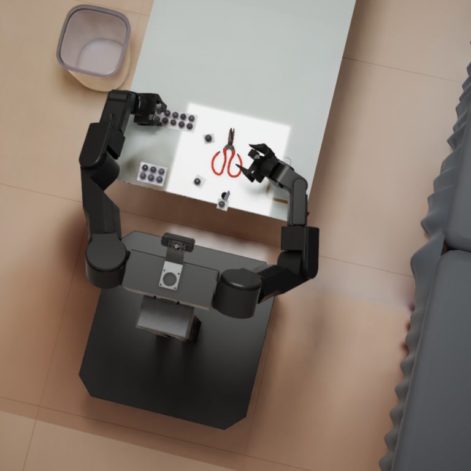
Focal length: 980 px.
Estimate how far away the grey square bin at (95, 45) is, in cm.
381.3
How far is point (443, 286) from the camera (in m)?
3.324
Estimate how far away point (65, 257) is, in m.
3.766
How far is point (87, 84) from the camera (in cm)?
378.2
